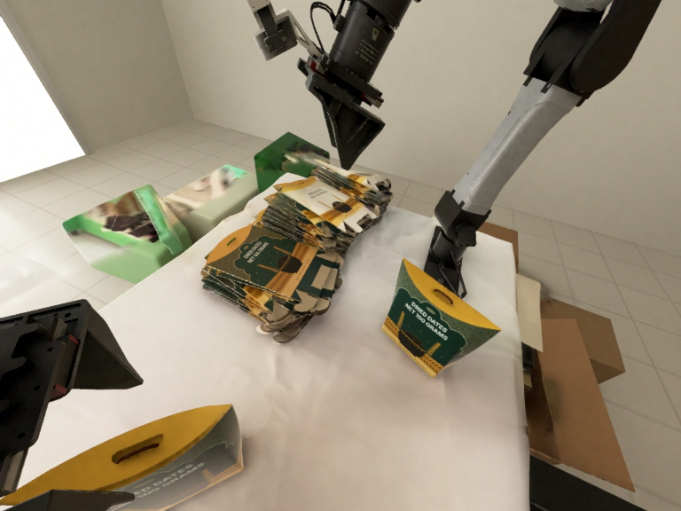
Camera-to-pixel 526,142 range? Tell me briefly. That's 38.1 centimetres.
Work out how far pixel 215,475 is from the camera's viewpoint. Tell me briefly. Estimated at 25.9 centimetres.
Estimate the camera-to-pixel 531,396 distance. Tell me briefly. 77.4 centimetres from the camera.
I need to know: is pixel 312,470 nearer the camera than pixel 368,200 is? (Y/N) Y.
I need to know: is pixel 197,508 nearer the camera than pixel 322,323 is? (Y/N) Y.
